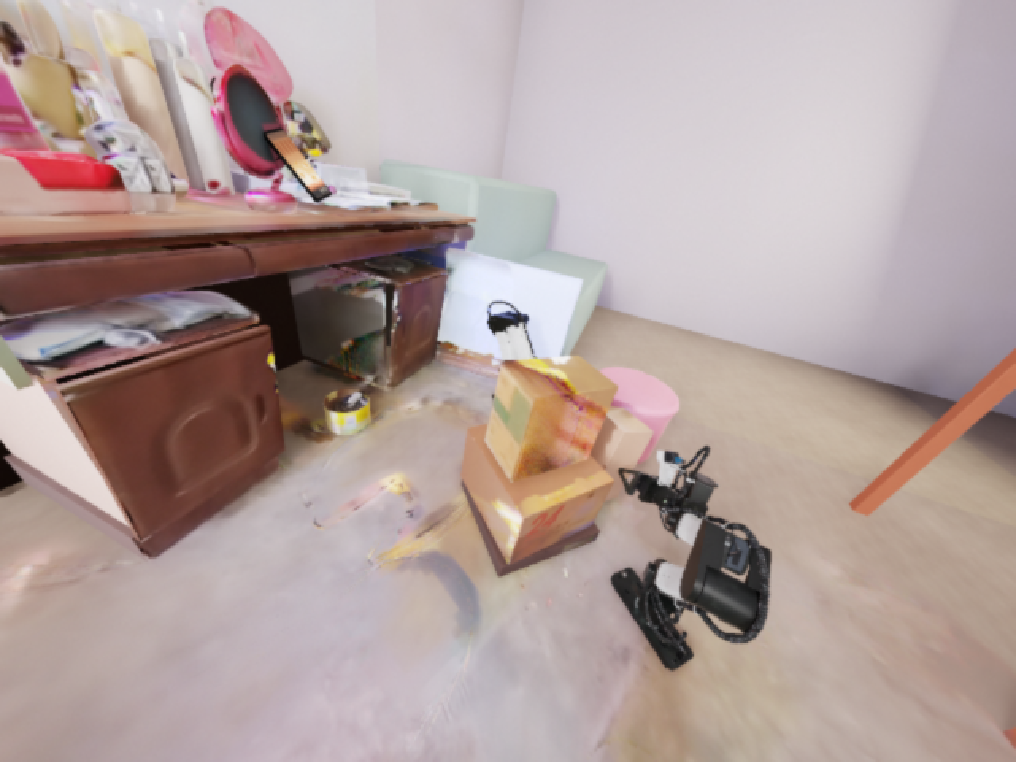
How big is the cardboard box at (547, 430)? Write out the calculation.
Actual size: about 27.7 cm
Opposite edges: (538, 474), (563, 357)
Size in pixels = sqrt((563 - 538)^2 + (474 - 357)^2) = 120 px
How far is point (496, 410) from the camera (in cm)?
75.8
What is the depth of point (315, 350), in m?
1.379
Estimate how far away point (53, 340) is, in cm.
48.9
